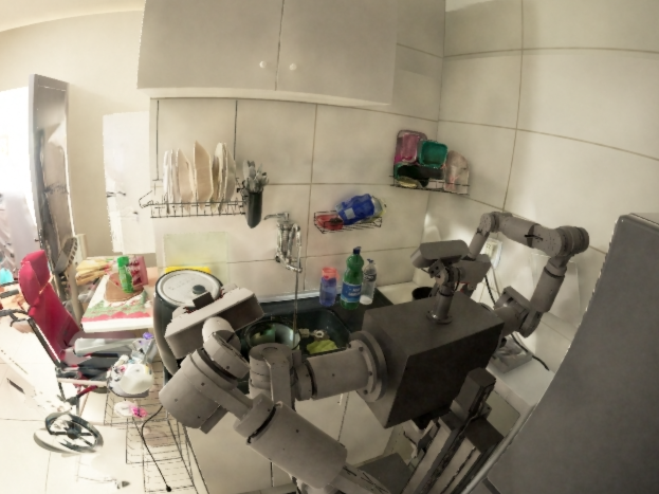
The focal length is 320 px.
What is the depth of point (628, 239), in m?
0.254
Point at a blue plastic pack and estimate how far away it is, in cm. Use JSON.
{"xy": [352, 207], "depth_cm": 133.6}
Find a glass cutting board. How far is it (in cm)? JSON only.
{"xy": [213, 255], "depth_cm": 126.6}
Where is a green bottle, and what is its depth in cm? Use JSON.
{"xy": [353, 289], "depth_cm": 141.8}
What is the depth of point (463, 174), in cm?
129.5
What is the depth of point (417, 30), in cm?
125.6
